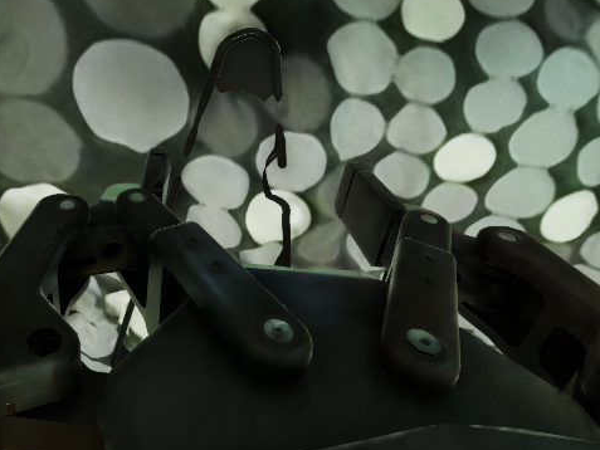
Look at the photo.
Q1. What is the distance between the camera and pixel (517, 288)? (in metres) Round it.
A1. 0.14

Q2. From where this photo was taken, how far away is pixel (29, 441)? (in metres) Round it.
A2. 0.06

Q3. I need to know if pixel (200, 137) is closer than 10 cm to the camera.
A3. no

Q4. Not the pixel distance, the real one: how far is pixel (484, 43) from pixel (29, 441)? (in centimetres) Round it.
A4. 34

